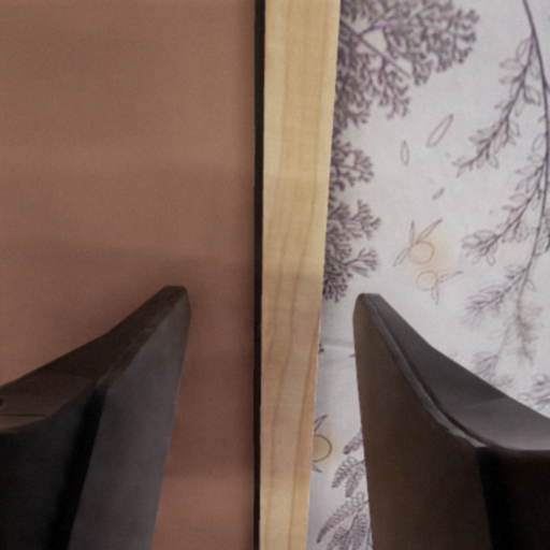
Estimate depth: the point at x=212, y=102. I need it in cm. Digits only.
14.4
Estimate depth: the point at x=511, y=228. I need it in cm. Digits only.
17.0
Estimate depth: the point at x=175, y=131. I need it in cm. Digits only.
14.8
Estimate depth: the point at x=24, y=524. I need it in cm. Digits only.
6.9
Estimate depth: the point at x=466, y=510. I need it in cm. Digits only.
7.0
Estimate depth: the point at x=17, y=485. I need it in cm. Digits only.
6.7
